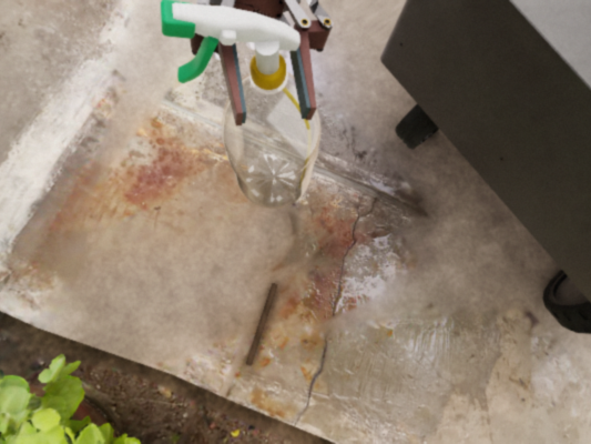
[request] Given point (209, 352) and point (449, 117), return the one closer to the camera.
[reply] point (449, 117)
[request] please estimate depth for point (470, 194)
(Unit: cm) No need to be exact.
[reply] 68 cm
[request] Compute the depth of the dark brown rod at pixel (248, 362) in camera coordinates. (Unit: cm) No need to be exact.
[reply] 61 cm
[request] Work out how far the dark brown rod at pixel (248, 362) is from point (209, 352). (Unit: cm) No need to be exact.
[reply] 7 cm
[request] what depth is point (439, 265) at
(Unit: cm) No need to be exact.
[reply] 66 cm
